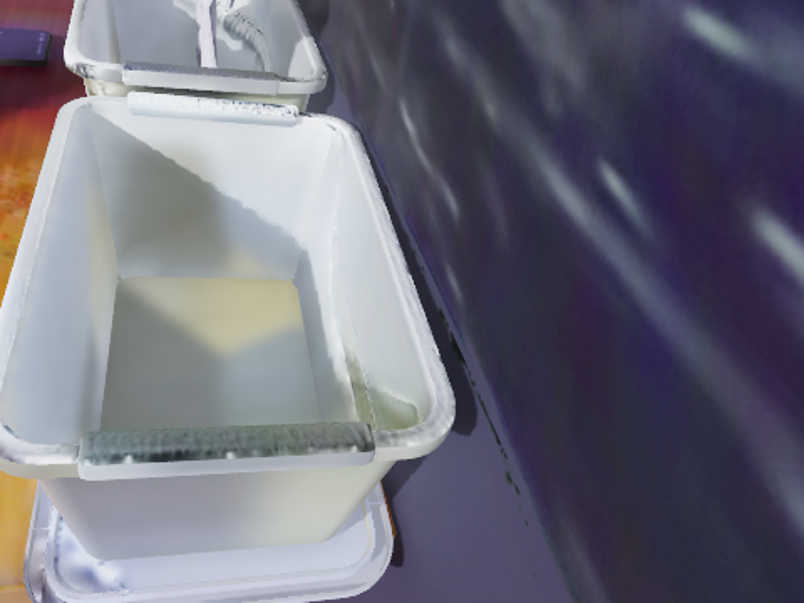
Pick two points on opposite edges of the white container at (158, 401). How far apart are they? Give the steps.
Physical size ≈ 24.3 cm
Edge pixels: (185, 95), (224, 550)
Size in the image = √((224 − 185)² + (550 − 95)²) = 457 px
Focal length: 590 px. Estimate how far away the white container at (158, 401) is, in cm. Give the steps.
Depth = focal length × physical size / size in the image = 590 × 24.3 / 457 = 31.4 cm
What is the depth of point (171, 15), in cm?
54.9
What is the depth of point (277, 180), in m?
0.382
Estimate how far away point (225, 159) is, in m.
0.366
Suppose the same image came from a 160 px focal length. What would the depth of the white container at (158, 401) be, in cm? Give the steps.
Depth = focal length × physical size / size in the image = 160 × 24.3 / 457 = 8.5 cm
